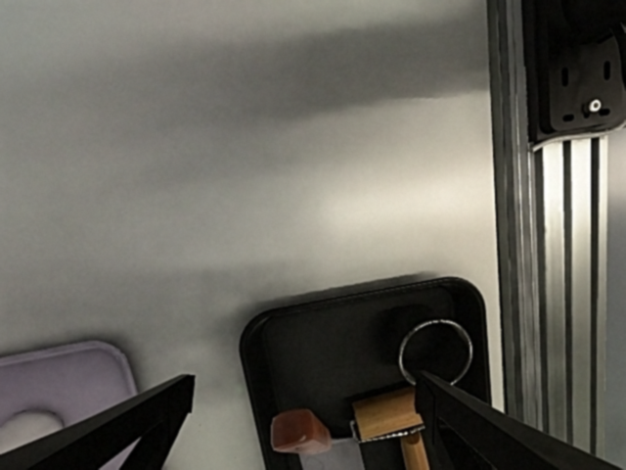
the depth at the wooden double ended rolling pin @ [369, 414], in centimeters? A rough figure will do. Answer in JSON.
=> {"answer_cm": 19}
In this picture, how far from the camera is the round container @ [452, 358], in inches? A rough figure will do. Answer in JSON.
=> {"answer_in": 8}
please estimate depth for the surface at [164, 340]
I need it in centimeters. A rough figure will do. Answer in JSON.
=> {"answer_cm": 20}
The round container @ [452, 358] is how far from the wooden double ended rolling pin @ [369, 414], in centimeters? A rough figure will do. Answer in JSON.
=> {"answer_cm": 10}
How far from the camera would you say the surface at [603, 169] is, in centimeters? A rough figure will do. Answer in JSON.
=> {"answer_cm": 19}
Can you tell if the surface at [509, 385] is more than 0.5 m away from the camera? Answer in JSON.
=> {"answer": false}
